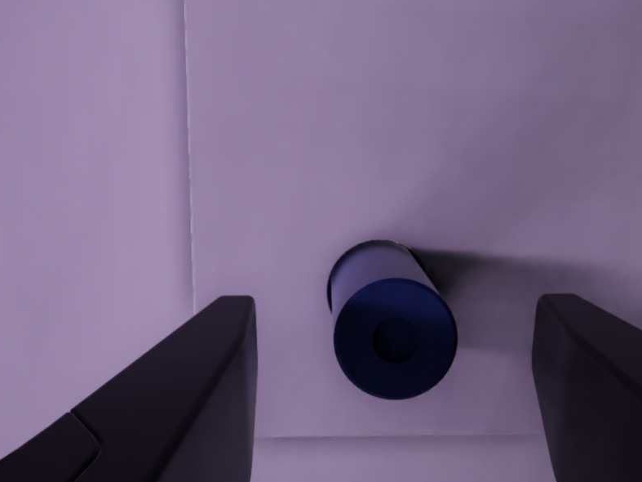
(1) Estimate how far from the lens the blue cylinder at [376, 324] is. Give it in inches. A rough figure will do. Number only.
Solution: 5
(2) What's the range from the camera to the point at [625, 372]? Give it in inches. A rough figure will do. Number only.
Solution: 3
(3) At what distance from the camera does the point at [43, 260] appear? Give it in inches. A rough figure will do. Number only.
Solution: 6
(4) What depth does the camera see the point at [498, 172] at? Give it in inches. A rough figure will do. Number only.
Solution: 6
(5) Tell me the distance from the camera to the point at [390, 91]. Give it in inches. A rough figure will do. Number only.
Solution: 6
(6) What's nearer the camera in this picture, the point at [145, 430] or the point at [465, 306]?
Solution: point at [145, 430]
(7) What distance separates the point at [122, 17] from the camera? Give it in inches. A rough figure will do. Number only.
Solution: 6
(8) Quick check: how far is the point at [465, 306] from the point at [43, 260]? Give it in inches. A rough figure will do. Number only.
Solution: 3
